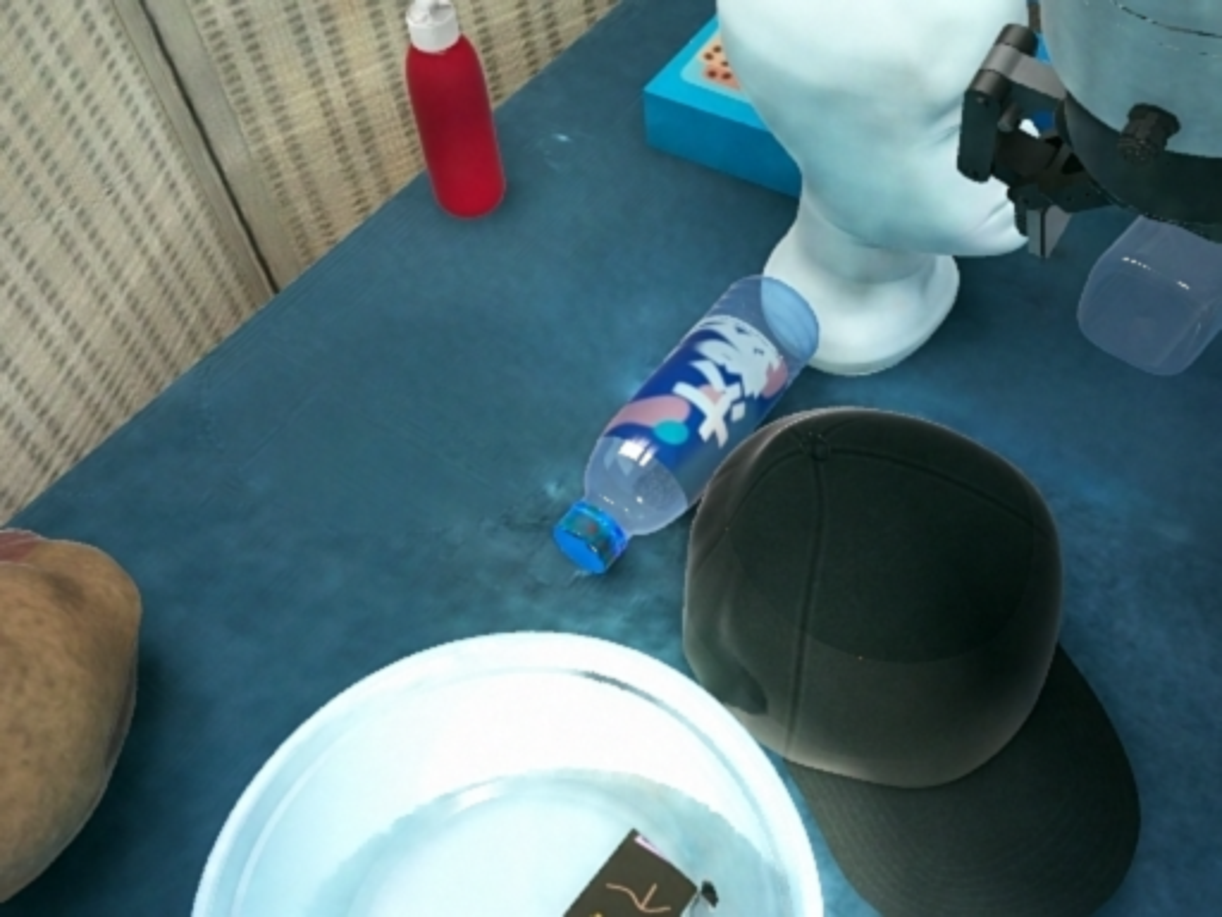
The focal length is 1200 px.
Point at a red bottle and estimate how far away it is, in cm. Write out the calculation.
Position in the image: (454, 99)
Edge pixels: (418, 134), (493, 119)
Apparent size = √((493 - 418)² + (134 - 119)²) = 76 px
Physical size ≈ 5.3 cm
Distance from the camera = focal length × physical size / apparent size = 1200 × 5.3 / 76 = 83.7 cm
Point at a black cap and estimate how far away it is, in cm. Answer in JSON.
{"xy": [879, 684], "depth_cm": 53.3}
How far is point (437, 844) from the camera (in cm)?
60.3
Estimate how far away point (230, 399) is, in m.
0.798
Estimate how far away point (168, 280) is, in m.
1.034
